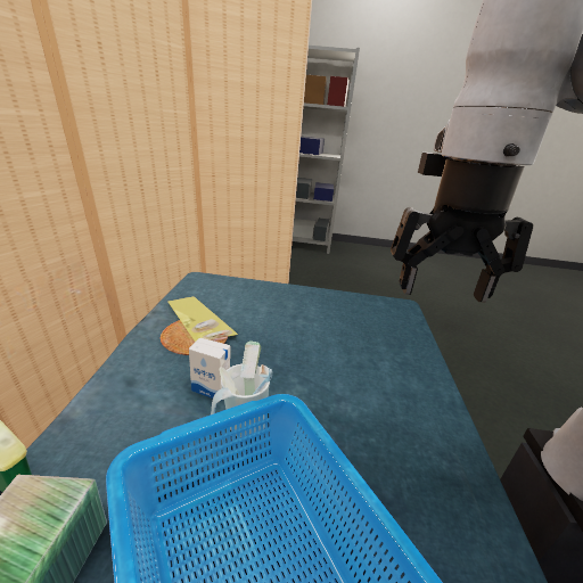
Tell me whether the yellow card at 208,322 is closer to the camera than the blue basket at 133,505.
No

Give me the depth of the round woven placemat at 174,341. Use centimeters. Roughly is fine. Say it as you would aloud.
Seventy-nine centimetres

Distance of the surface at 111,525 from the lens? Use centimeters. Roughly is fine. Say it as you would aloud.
Thirty-four centimetres

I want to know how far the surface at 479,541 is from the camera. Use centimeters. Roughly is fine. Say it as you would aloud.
Forty-six centimetres

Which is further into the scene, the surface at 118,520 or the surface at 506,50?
The surface at 118,520

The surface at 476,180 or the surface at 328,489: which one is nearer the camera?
The surface at 476,180

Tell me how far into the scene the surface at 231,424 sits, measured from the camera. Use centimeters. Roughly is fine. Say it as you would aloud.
Forty-eight centimetres

